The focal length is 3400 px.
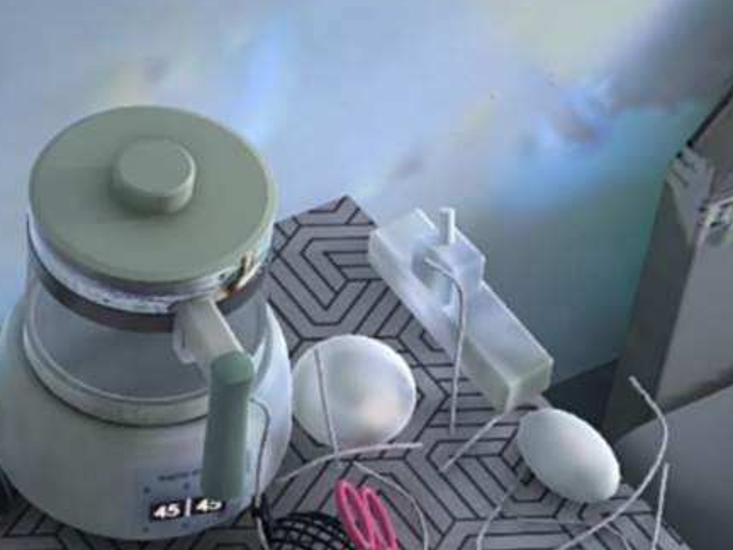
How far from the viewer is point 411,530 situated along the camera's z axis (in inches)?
81.83

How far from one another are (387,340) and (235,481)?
0.270 m

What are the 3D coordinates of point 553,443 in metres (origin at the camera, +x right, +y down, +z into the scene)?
(0.115, 0.104, 2.098)

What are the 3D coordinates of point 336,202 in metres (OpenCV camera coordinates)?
(-0.020, -0.048, 2.267)

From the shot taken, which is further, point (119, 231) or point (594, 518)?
point (594, 518)

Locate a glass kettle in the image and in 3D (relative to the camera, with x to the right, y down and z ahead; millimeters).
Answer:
[89, 353], at (-159, 45, 1950)

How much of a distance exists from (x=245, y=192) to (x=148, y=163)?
0.059 meters

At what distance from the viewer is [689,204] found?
236.9 centimetres

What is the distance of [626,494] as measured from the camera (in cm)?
211.3

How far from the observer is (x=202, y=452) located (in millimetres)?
1993

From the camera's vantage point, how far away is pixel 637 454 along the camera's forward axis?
243.5cm

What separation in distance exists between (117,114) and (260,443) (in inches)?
8.44

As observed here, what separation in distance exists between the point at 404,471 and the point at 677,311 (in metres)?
0.390

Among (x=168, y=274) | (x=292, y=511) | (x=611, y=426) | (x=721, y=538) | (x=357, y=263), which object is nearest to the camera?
(x=168, y=274)

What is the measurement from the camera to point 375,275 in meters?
2.224

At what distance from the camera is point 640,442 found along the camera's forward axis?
2.440m

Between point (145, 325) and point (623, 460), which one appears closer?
point (145, 325)

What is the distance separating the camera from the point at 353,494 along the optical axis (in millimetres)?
2045
